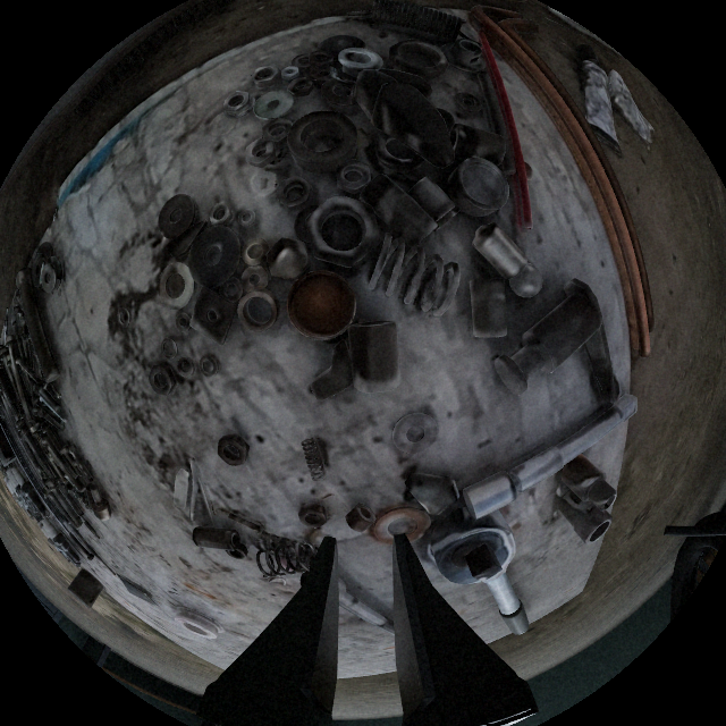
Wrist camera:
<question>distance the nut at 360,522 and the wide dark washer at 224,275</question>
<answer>12.2 centimetres</answer>
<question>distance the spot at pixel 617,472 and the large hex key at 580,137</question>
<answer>22.6 centimetres</answer>
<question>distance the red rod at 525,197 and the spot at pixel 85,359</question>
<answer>23.7 centimetres</answer>
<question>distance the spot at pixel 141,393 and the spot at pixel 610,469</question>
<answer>30.5 centimetres</answer>
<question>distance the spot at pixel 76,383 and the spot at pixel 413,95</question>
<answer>22.6 centimetres</answer>
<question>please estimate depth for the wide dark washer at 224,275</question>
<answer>9.4 centimetres</answer>
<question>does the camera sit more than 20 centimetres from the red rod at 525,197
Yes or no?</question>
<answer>no</answer>
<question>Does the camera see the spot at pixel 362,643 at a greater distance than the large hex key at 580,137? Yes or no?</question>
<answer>yes</answer>
